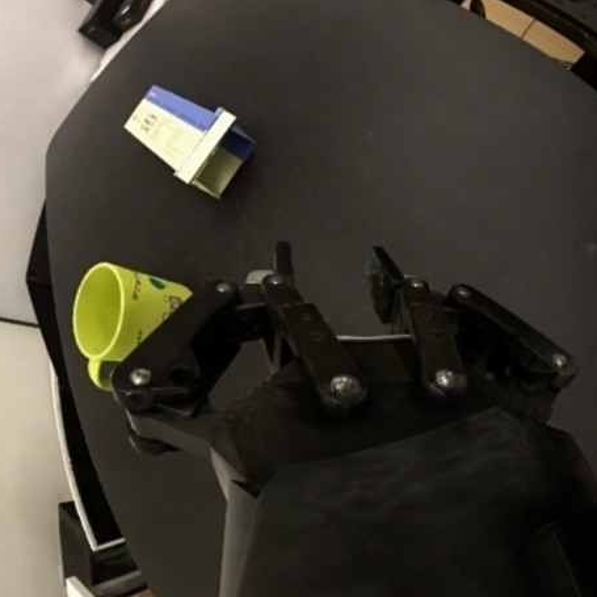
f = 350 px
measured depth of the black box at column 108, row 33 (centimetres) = 84
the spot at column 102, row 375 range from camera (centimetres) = 40
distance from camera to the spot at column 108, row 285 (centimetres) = 31
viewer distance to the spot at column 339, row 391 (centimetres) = 8
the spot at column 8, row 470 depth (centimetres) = 82
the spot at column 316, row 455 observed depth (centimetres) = 7
